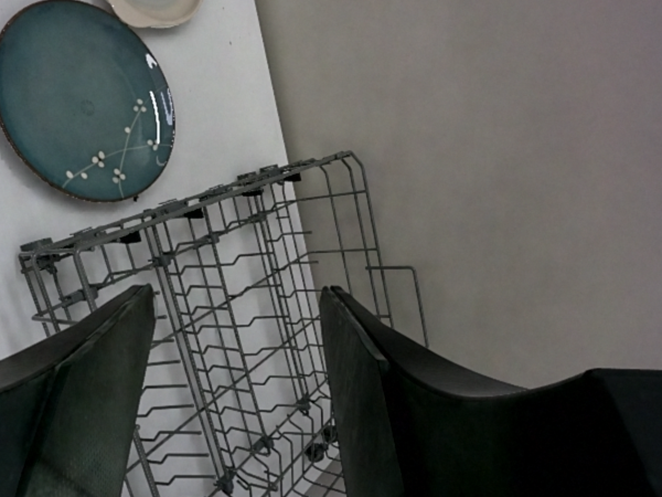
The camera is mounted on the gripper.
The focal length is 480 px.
Estimate the real-world distance between the grey wire dish rack at x=42, y=257 and the teal plate at x=102, y=117. Round it. Write numbers in words.
eighteen centimetres

How far from the camera would you say the surface at x=93, y=156 is? Round it. Write numbers in words.
fifty centimetres

The grey wire dish rack at x=42, y=257 and the surface at x=23, y=404: which is further from the camera?
the grey wire dish rack at x=42, y=257

What distance separates the teal plate at x=102, y=117 from the camera? Round it. Write numbers in words.
fifty-one centimetres

